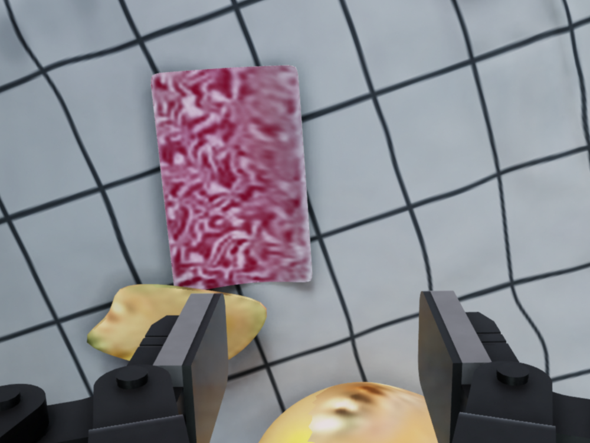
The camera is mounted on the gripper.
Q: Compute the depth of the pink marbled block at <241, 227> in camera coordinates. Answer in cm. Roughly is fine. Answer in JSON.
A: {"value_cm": 28}
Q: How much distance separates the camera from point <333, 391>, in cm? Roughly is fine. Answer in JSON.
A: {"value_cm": 27}
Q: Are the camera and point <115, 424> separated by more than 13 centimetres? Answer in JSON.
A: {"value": false}
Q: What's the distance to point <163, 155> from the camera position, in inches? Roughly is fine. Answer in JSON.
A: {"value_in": 11}
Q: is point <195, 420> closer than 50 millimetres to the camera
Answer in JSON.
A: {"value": false}
